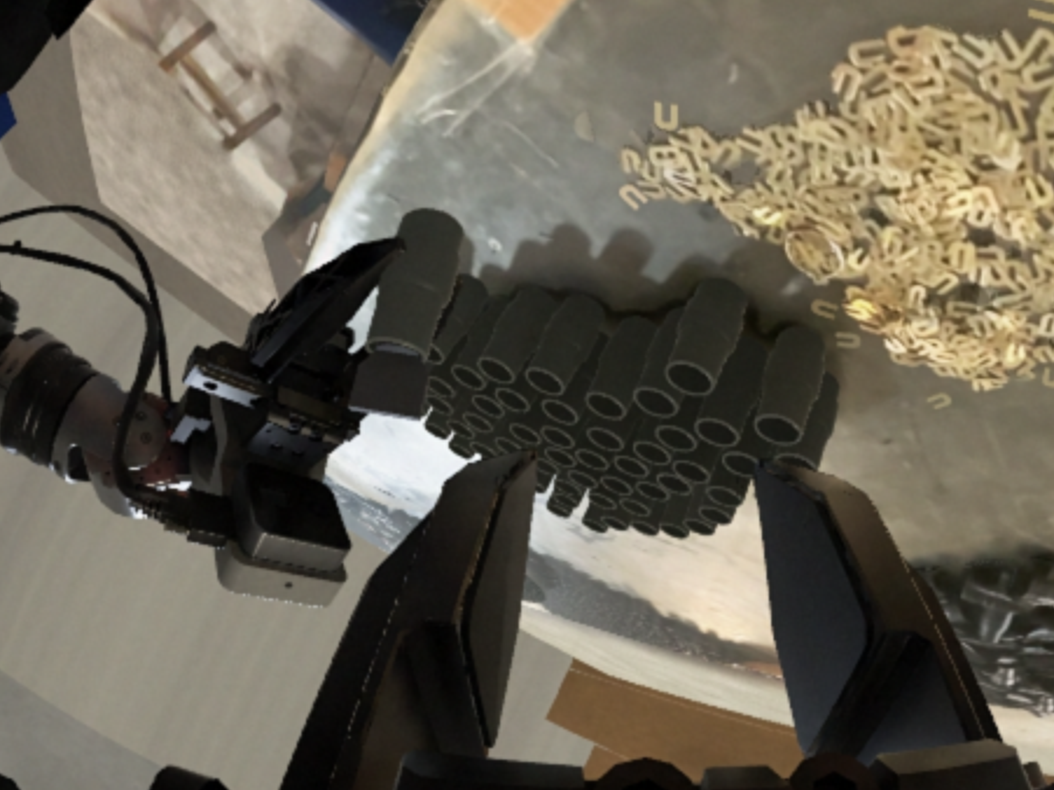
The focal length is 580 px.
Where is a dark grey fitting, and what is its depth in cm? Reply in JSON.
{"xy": [510, 358], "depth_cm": 28.2}
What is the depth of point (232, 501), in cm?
19.2
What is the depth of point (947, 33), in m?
0.099
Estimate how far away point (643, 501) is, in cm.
36.2
